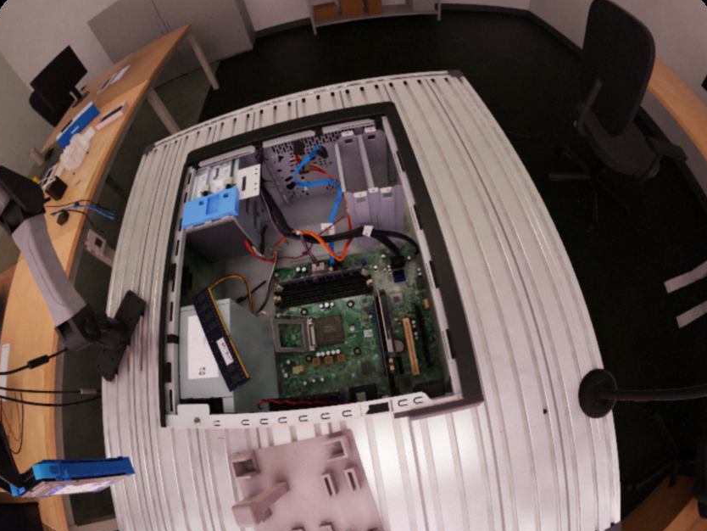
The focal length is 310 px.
How far off is the hard drive at pixel (x=64, y=475) from whoever took this picture?
A: 4.0cm
B: 34.9cm
C: 16.9cm
D: 8.2cm
C
Estimate how far from the lens the blue box at pixel (x=87, y=111) is.
A: 119.3cm
B: 183.0cm
C: 77.7cm
D: 50.7cm
A
Work out which of the spot at pixel (x=620, y=354) and the memory module at pixel (x=220, y=349) is closer to the camera.
A: the memory module at pixel (x=220, y=349)
B: the spot at pixel (x=620, y=354)
A
Quick one: the parts holder tray at pixel (x=307, y=483) nearer the lens than the spot at pixel (x=525, y=288)?
A: No
B: Yes
B
